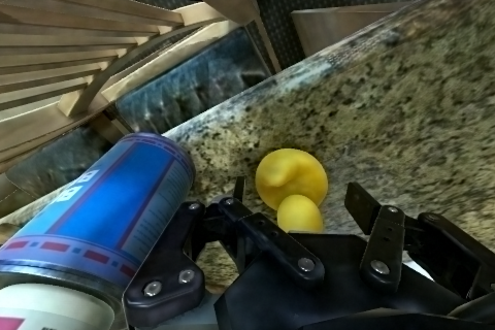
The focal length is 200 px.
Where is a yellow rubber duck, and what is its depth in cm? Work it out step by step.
Position in the image: (305, 180)
Edges: (257, 190), (326, 190)
Span in pixels = 326 − 257 = 69 px
Physical span ≈ 6.0 cm
Depth = focal length × physical span / span in pixels = 200 × 6.0 / 69 = 17.4 cm
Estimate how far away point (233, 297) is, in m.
0.064
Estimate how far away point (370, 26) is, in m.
0.140
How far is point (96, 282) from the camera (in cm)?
8.7
